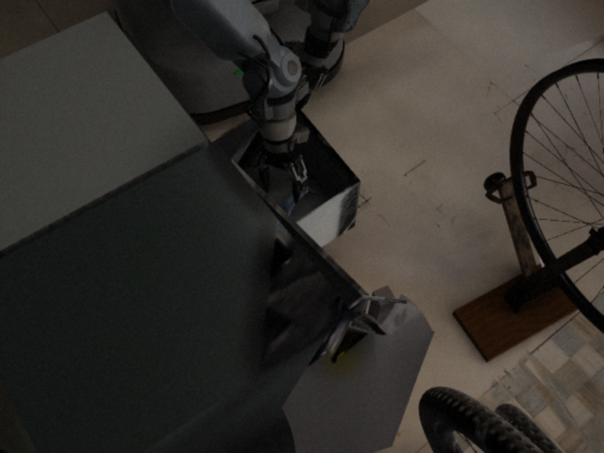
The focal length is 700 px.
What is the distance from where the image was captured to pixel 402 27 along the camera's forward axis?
2169mm

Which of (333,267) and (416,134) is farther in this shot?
(416,134)

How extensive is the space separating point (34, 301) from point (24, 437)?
0.841 meters

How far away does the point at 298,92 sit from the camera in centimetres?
134.6

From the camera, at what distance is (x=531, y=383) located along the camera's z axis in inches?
63.20

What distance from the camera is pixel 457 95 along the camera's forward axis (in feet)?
6.670

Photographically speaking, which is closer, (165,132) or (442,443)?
(165,132)

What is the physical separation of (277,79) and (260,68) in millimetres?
36

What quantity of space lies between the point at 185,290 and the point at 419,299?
96.2cm

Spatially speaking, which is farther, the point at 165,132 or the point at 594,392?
the point at 594,392

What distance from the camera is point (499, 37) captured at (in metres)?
2.150

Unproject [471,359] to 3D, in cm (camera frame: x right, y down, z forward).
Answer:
(39.7, 31.1, 163.4)

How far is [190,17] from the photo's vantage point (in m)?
1.146

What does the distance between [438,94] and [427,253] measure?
1.733ft

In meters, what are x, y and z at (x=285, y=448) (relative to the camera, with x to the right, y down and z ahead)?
(-0.029, 0.385, 1.207)

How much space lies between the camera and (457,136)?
1.959 meters

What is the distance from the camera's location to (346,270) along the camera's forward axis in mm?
1750
